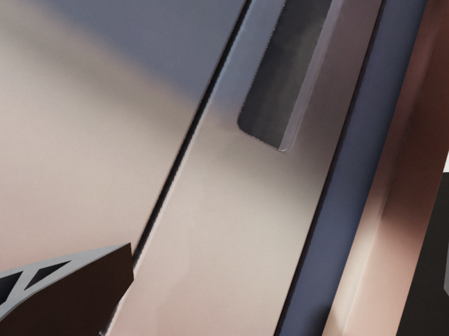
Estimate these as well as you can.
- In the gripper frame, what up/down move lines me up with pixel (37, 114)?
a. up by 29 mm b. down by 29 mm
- a.
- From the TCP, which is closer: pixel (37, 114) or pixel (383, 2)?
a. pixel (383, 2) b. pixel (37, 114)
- b.
